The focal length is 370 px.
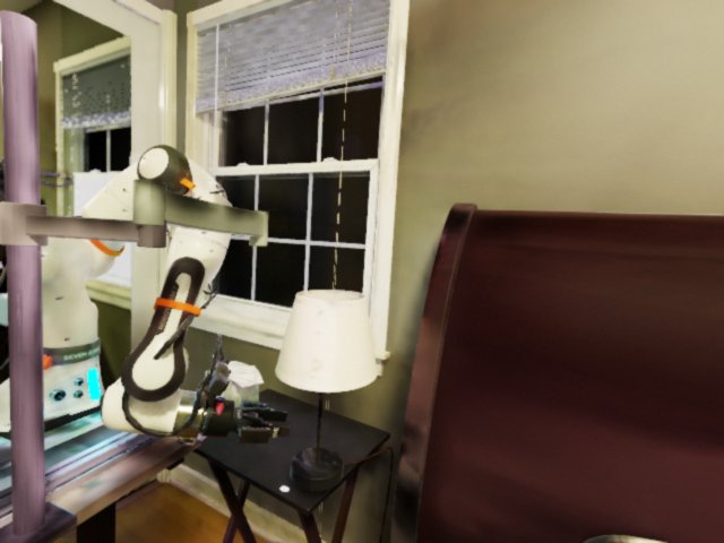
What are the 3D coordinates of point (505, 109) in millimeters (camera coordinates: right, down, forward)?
(376, -427, 967)

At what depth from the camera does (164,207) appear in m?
0.506

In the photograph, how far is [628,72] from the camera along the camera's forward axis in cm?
83.7

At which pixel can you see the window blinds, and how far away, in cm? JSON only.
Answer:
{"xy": [364, 69], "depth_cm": 114.7}

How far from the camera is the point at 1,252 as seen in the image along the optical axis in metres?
1.182

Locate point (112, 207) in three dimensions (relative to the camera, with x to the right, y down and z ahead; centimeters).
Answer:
(-54.6, -14.0, 80.4)

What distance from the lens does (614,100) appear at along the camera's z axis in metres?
0.852

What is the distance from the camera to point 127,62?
4.734 ft

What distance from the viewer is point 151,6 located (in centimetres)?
148.5

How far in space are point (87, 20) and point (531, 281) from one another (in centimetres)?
171.2

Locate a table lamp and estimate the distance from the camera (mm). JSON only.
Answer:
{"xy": [343, 344], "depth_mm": 744}

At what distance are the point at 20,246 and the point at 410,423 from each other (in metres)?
0.742

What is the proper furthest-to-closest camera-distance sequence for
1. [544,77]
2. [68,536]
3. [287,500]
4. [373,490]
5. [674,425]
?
[68,536]
[373,490]
[544,77]
[287,500]
[674,425]

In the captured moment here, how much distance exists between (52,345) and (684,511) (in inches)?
48.80

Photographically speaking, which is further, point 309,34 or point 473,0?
point 309,34

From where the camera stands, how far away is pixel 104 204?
31.57 inches

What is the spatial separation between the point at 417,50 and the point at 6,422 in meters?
1.338

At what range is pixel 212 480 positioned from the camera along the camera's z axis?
1624 mm

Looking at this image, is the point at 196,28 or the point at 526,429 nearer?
the point at 526,429
